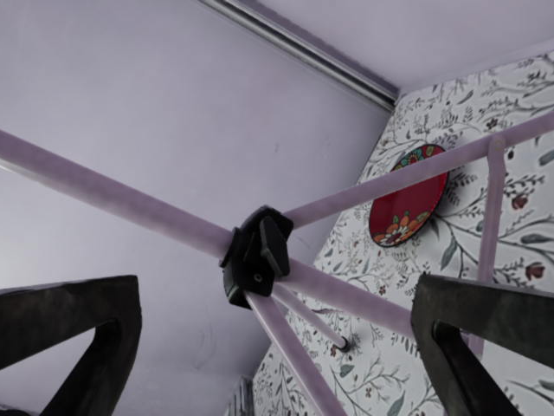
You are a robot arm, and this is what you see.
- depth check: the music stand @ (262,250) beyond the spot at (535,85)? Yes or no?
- no
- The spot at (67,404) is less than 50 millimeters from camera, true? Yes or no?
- no
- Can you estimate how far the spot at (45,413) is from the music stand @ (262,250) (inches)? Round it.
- That's roughly 5 inches.
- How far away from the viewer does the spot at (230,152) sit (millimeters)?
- Close to 711 millimeters.
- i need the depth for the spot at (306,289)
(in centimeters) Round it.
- The camera is 21 centimeters from the spot at (306,289).
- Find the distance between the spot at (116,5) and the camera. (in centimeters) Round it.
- The camera is 63 centimeters from the spot at (116,5).
